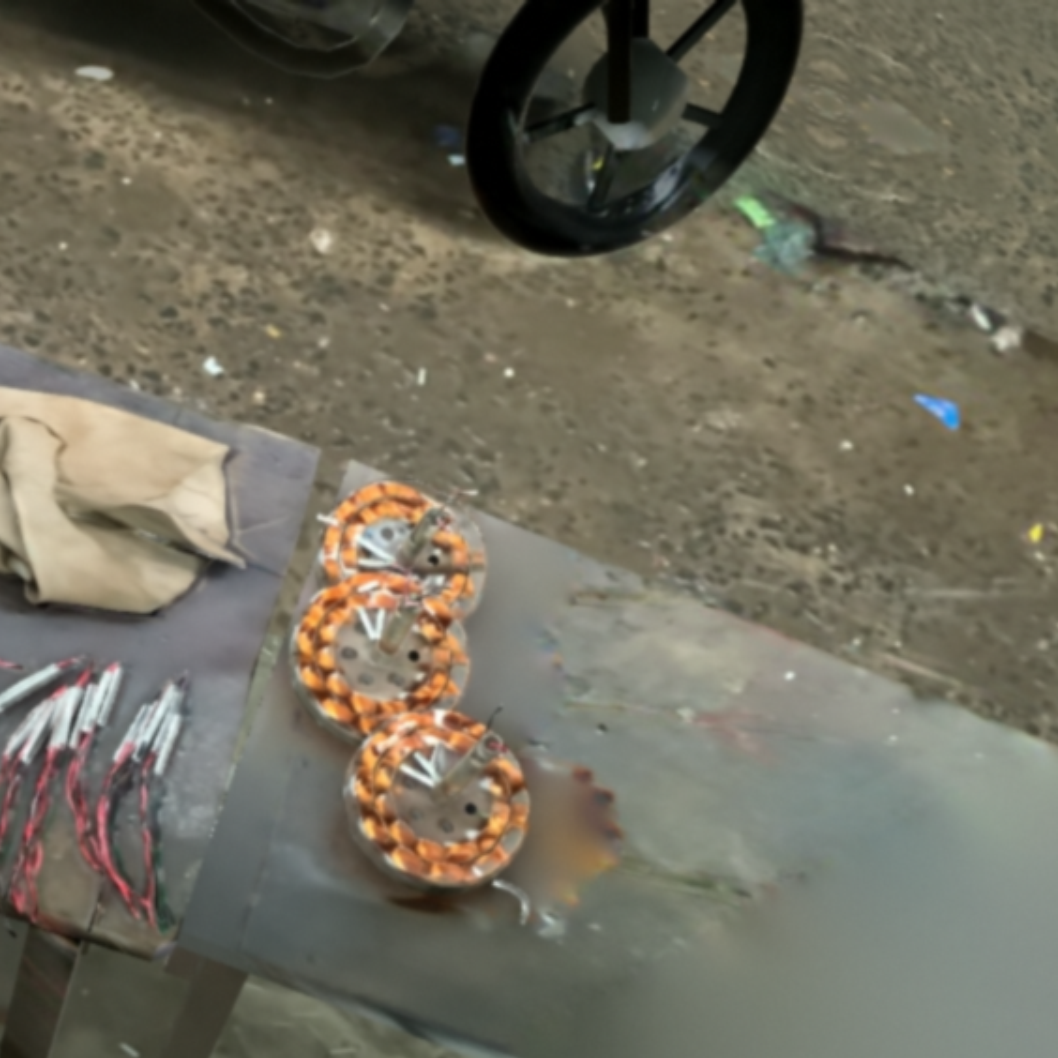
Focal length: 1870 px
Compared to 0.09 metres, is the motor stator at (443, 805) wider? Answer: Yep.
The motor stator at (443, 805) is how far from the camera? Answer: 1.20 metres.
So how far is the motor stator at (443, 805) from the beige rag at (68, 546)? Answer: 0.29 metres.
